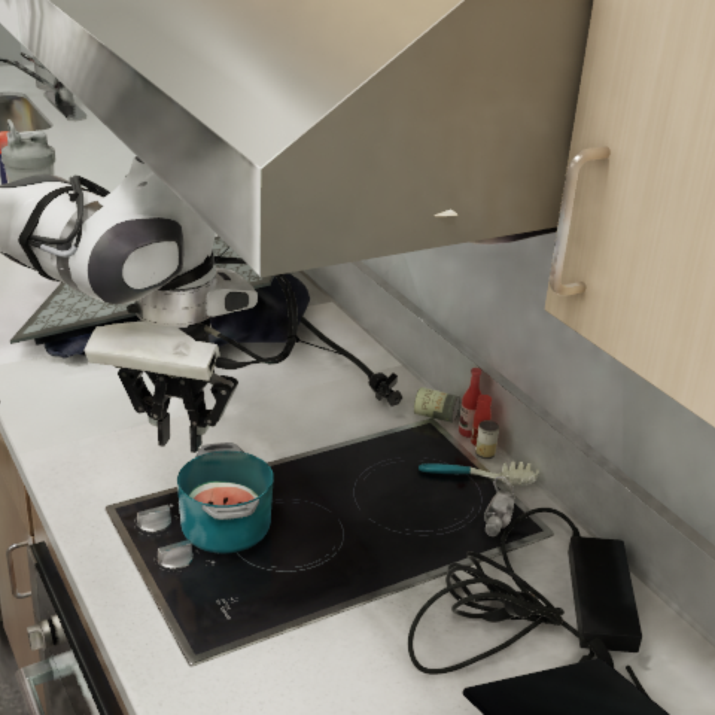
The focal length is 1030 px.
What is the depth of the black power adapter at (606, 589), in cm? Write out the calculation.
Physical size ≈ 7.4 cm
Edge pixels: (573, 594), (632, 586)
Size in pixels = sqrt((632 - 573)^2 + (594 - 586)^2) = 60 px
Distance from the camera = focal length * physical size / size in pixels = 1030 * 7.4 / 60 = 127.0 cm
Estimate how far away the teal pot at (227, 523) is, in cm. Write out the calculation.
Physical size ≈ 10.9 cm
Edge pixels: (179, 498), (272, 498)
Size in pixels = 272 - 179 = 93 px
Distance from the camera = focal length * physical size / size in pixels = 1030 * 10.9 / 93 = 120.7 cm
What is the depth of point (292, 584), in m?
1.208
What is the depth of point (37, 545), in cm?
143.4
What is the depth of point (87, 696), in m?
1.242
